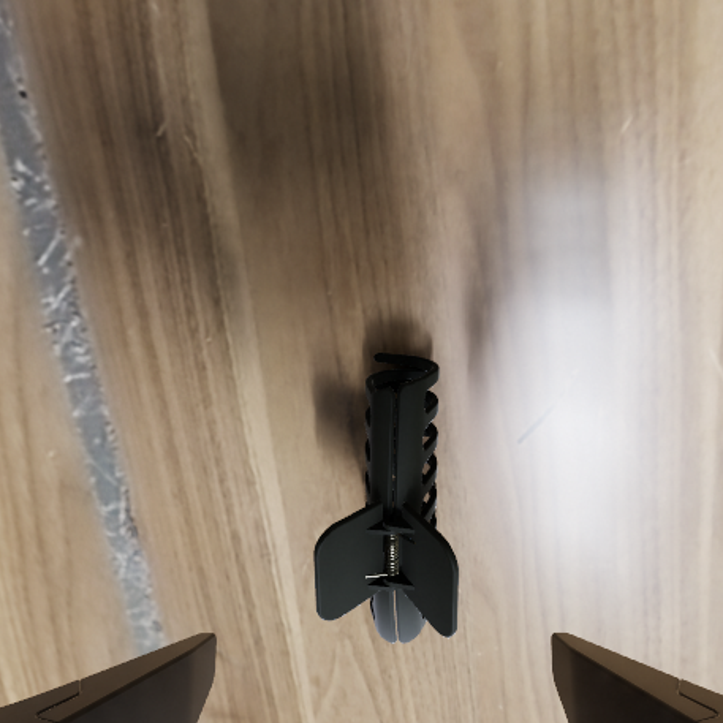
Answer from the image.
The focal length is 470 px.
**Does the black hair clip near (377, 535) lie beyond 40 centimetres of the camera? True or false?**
False

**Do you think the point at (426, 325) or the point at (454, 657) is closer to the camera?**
I'd say the point at (426, 325).

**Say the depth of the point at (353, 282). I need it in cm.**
Approximately 17.9 centimetres.

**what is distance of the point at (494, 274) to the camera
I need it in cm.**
About 16.6 centimetres.

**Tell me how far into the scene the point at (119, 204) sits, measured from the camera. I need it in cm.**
It's about 18.6 centimetres away.

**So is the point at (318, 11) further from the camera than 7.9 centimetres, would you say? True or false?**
True

